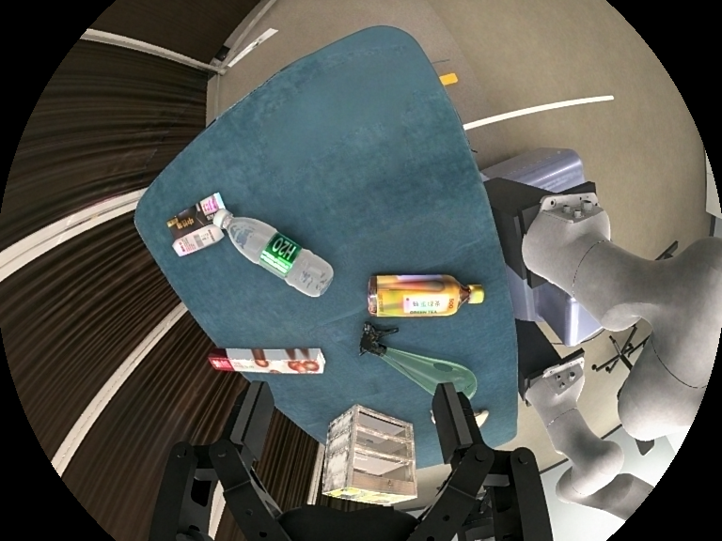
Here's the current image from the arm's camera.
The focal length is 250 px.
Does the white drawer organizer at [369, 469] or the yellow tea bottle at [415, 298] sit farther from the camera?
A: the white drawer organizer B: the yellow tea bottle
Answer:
A
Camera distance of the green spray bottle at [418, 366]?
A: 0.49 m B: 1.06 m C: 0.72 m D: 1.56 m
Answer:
A
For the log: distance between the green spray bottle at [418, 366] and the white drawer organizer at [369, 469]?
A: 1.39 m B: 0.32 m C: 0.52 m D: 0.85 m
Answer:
B
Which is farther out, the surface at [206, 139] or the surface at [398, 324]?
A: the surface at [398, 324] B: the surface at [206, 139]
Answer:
A
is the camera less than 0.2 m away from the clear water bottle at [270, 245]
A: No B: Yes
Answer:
A
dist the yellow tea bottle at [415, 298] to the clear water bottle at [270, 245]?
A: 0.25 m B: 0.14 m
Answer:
A
